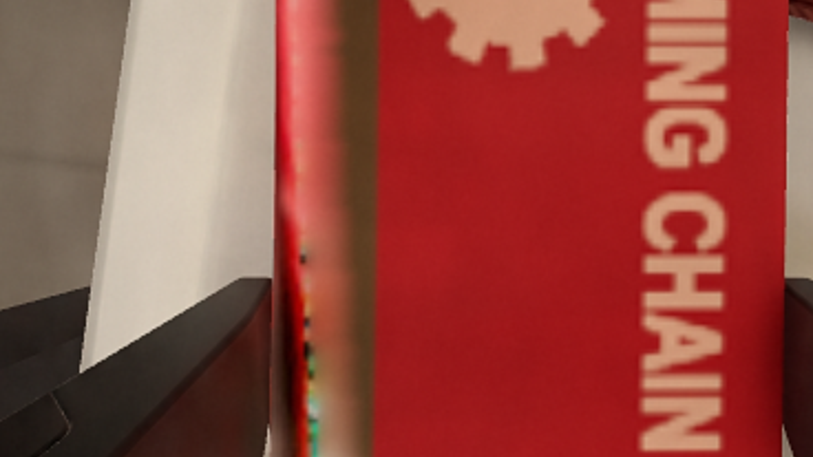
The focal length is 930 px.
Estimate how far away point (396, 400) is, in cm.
10.4
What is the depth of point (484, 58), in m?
0.10
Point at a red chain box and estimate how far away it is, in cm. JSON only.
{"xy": [445, 186], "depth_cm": 10.4}
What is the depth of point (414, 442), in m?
0.10
